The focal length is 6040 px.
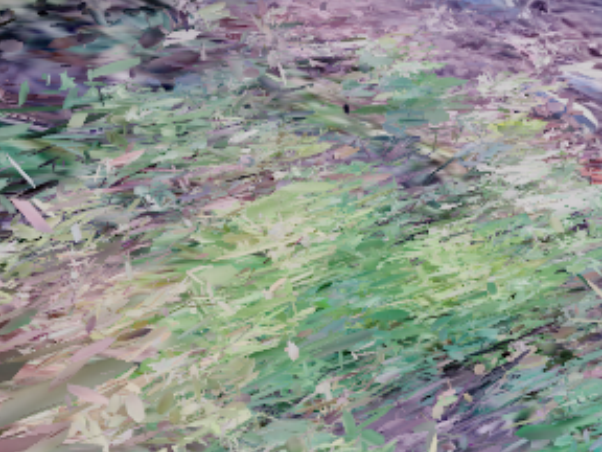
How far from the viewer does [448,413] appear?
423.9 centimetres

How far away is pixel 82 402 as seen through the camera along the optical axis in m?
4.03

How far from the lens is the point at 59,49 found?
185.68 inches

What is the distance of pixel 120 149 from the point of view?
454.0 cm

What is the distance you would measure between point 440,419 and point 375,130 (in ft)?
1.49

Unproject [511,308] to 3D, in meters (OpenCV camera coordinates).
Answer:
(0.149, 0.058, 4.267)

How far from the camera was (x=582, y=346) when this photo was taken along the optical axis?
4341mm

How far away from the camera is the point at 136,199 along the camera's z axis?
14.059 ft

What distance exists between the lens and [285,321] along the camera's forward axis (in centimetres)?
416.8

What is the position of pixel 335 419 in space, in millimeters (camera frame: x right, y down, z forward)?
(23, 132, 4109)

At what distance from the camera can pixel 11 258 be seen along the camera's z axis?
4.28m

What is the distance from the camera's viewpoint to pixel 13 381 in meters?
4.13

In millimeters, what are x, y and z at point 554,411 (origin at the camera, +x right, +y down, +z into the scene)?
(180, 131, 4271)
